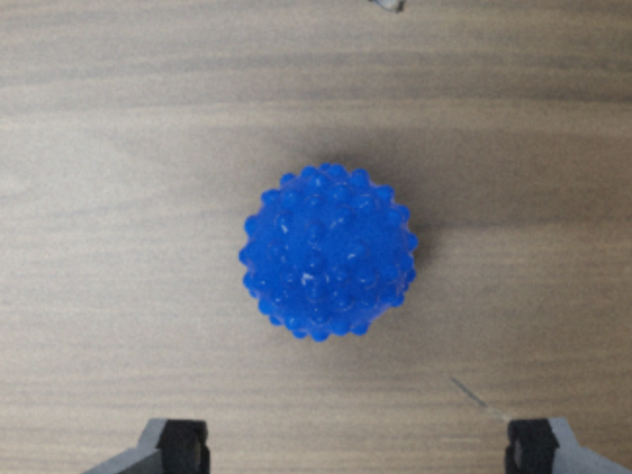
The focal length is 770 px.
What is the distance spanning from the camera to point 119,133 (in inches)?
11.30

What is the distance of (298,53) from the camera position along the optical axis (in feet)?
0.90

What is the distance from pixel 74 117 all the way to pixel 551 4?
0.607 ft

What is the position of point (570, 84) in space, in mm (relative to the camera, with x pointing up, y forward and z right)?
(58, 273, 95)

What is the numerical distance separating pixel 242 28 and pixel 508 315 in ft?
0.50

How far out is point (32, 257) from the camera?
0.30 meters

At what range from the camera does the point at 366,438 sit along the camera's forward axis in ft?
1.05

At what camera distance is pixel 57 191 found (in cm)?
29.5

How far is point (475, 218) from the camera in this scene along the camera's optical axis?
291mm

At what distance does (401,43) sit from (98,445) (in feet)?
0.71

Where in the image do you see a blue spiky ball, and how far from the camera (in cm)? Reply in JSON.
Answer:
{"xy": [335, 241], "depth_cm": 24.1}

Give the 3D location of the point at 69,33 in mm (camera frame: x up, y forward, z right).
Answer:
(77, 276, -94)

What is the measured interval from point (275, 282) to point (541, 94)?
0.12 meters

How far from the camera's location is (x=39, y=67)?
28.1 centimetres

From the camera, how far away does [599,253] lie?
0.959ft
